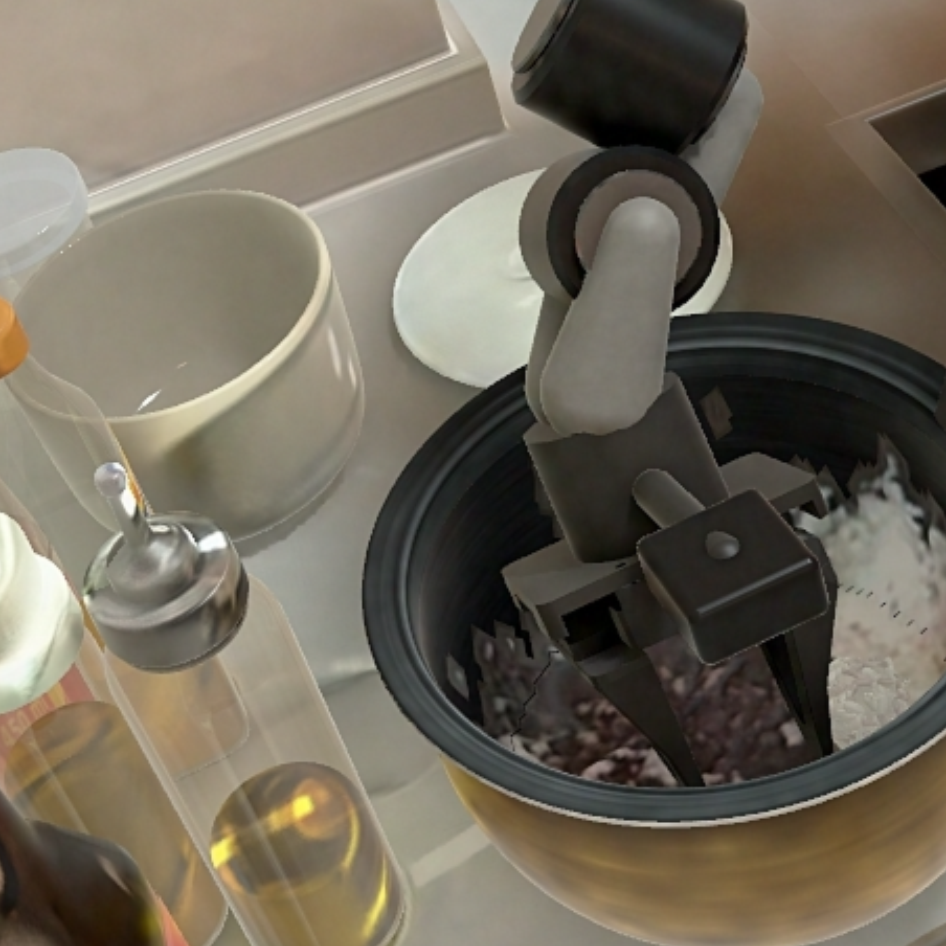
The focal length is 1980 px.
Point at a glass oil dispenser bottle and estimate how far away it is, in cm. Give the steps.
Position in the image: (235, 748)
Endpoints: (187, 830), (345, 749)
Size in the image = √((345 - 187)² + (830 - 749)²) = 178 px
Real size ≈ 6.4 cm
Depth = focal length × real size / size in the image = 1980 × 6.4 / 178 = 71.2 cm
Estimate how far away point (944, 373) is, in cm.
71.3
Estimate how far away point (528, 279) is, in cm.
99.9
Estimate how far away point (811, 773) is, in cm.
61.2
